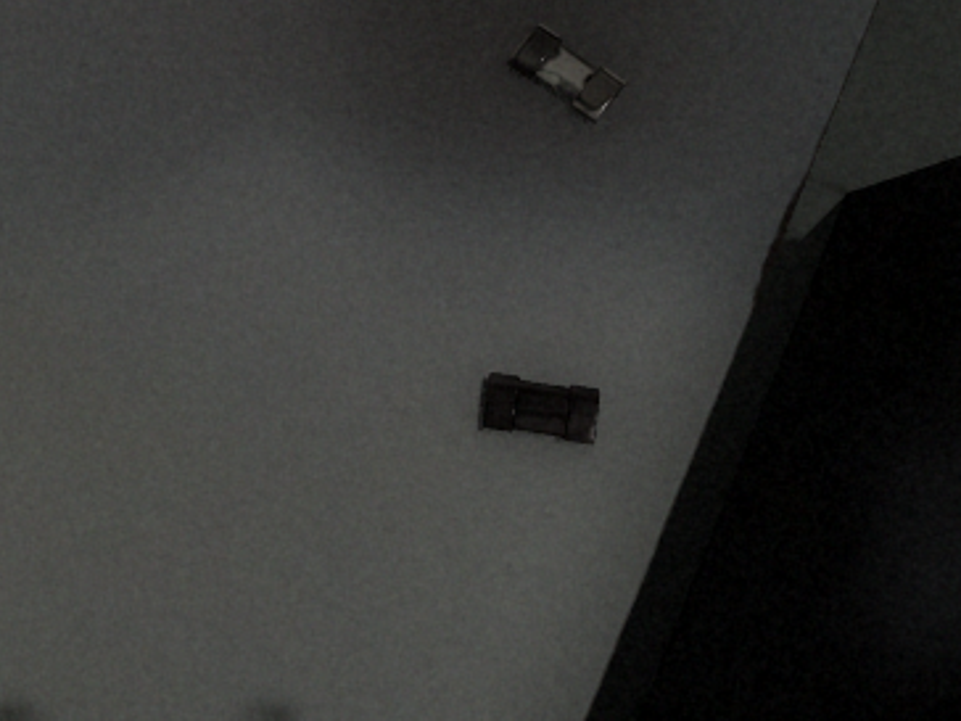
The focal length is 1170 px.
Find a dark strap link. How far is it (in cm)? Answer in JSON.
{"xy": [574, 418], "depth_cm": 20.1}
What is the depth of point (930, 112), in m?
1.046
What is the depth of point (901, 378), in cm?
72.2
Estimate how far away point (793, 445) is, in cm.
70.7
